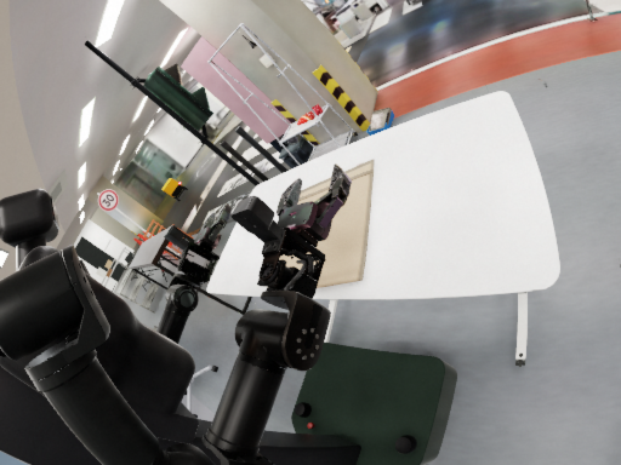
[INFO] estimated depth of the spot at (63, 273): 0.196 m
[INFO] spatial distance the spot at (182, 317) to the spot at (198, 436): 0.346 m
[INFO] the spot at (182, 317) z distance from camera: 0.697 m
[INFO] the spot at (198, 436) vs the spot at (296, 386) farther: The spot at (296, 386)
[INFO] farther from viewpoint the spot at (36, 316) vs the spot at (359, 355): The spot at (359, 355)
